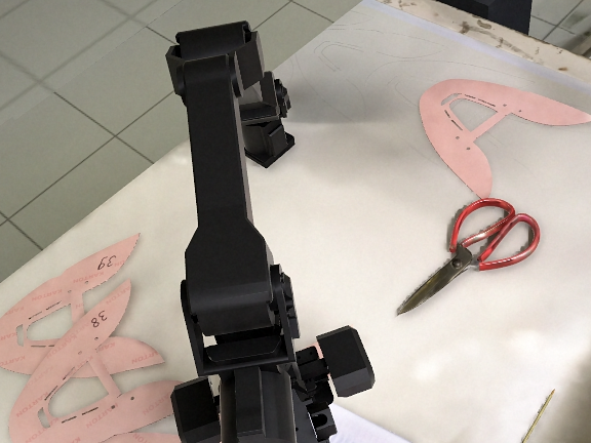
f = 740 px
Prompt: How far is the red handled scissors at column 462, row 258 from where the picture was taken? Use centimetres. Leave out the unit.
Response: 87.2

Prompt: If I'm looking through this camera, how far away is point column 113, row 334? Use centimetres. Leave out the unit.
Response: 89.4

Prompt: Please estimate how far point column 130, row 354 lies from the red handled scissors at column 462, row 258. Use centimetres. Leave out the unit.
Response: 40.7

